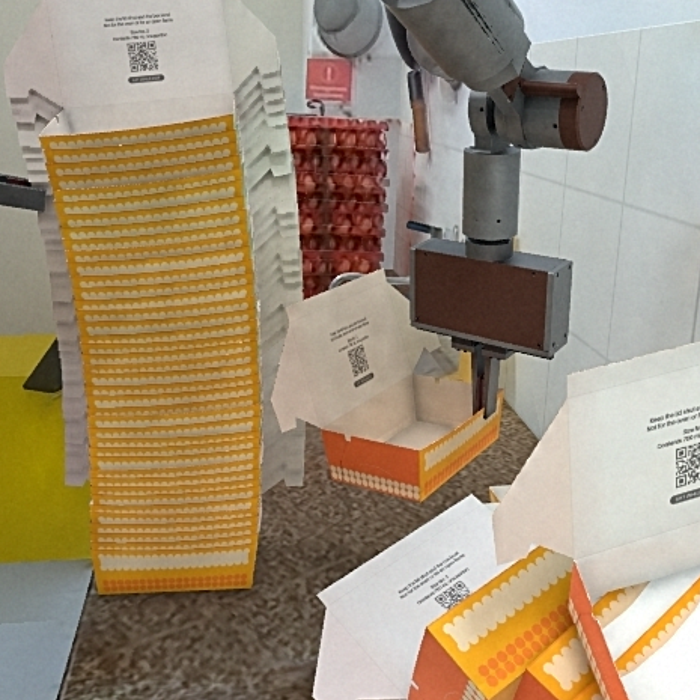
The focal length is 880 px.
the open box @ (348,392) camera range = 89.9 centimeters.
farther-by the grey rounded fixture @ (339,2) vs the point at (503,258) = 145.3 centimeters.
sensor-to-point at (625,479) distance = 51.9 centimeters.
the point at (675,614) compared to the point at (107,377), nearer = The point at (675,614).
